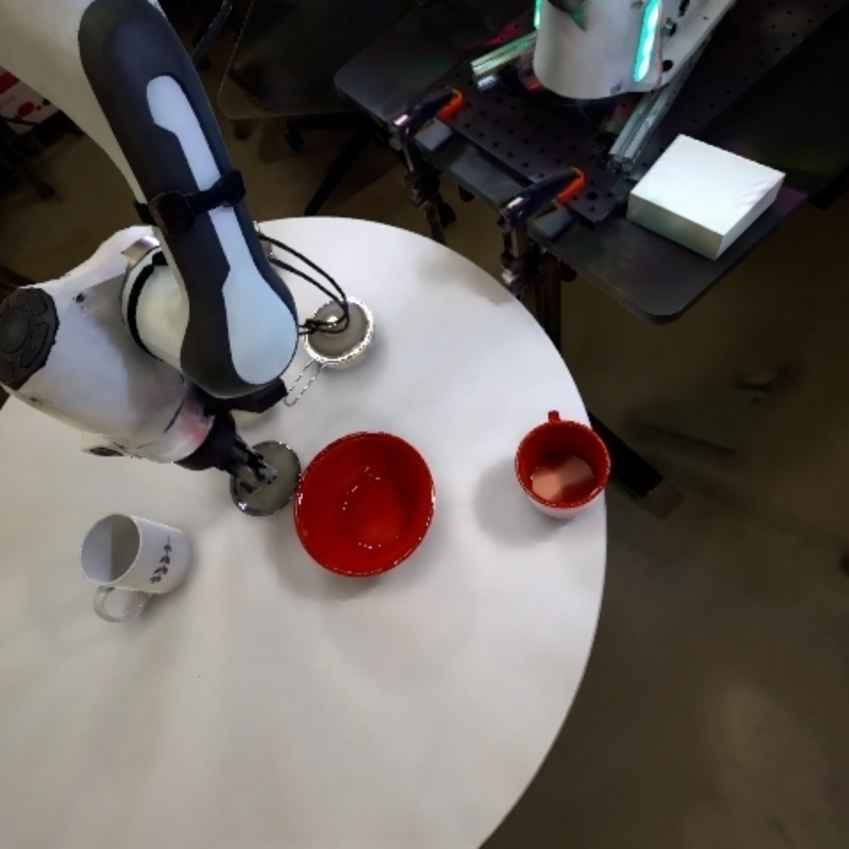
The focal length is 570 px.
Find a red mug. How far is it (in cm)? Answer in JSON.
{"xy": [577, 464], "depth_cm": 64.0}
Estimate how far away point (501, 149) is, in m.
0.671
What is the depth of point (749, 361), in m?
1.373
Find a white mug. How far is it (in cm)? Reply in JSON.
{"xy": [115, 559], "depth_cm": 69.4}
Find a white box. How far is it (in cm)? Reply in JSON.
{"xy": [734, 193], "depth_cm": 54.8}
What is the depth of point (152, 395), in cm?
46.8
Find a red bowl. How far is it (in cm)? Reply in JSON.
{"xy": [347, 489], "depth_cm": 69.2}
